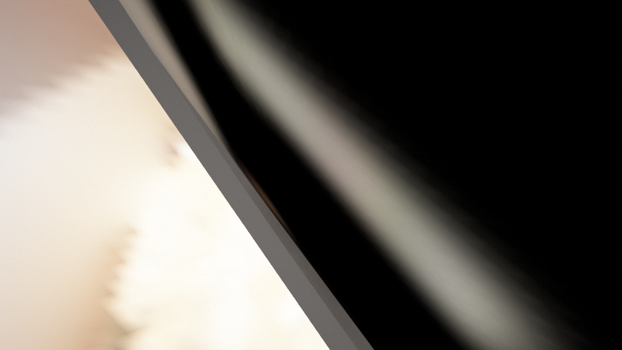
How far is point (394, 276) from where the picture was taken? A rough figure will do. approx. 24 inches
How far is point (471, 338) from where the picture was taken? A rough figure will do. approx. 19 inches
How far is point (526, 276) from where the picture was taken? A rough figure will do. approx. 11 inches
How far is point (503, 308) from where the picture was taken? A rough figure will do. approx. 14 inches
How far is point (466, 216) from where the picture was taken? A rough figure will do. approx. 12 inches
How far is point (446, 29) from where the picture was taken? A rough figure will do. approx. 8 inches
